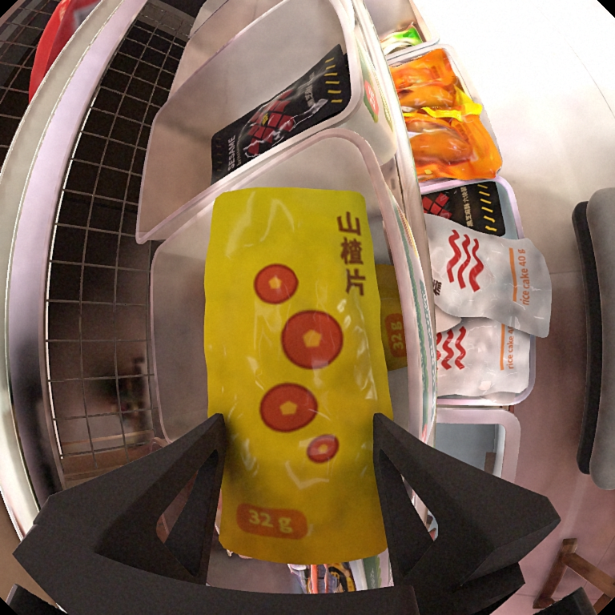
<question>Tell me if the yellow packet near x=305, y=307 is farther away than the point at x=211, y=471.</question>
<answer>yep</answer>
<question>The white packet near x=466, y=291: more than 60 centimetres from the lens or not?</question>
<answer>nope</answer>
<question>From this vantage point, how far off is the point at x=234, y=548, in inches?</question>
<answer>The camera is 3.6 inches from the point at x=234, y=548.</answer>
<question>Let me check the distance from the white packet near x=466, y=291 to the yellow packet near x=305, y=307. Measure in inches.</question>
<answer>I'd say 9.3 inches.</answer>
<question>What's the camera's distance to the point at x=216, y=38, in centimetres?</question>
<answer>I'd say 35.1 centimetres.</answer>
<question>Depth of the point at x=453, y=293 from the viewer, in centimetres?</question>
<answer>About 28.7 centimetres from the camera.</answer>
